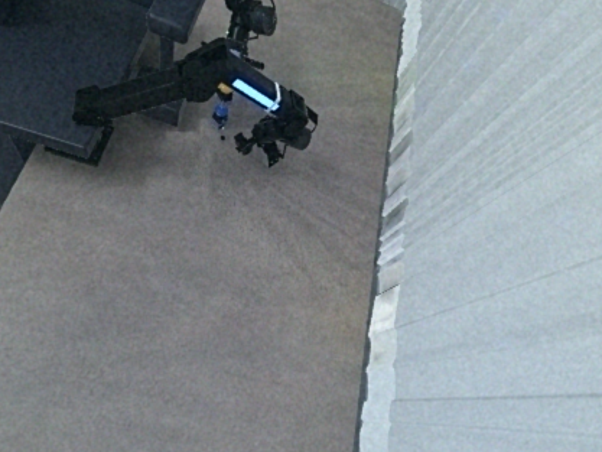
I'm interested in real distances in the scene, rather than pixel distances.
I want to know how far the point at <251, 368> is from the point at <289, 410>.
About 13.7 centimeters, straight-line.
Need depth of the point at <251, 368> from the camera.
Around 89.0 centimeters.
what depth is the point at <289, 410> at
It's about 87.4 centimeters away.
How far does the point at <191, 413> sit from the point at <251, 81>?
~74.7 centimeters
